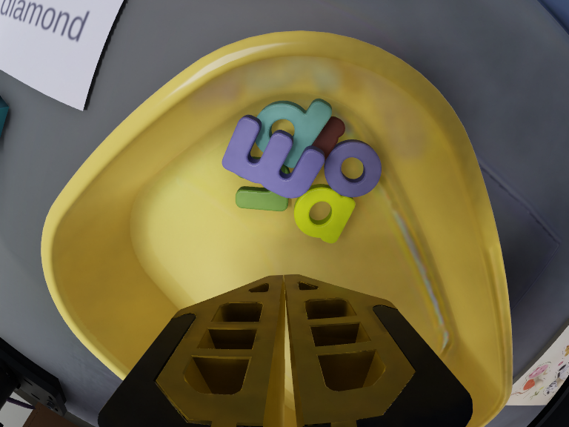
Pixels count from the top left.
The animal puzzle board at x=527, y=398 lies at roughly 0.205 m from the camera.
The camera is separated from the spot at pixel x=175, y=188 by 0.132 m.
The spot at pixel x=412, y=161 has a depth from the camera of 0.093 m.
In the real scene, the animal puzzle board at x=527, y=398 and the spot at pixel x=168, y=148 are separated by 0.413 m, point to point.
Seen from the camera, the spot at pixel x=168, y=148 lies at a depth of 0.097 m.
The spot at pixel x=313, y=110 is at a depth of 0.104 m.
In camera coordinates, the spot at pixel x=265, y=95 has a depth of 0.103 m.
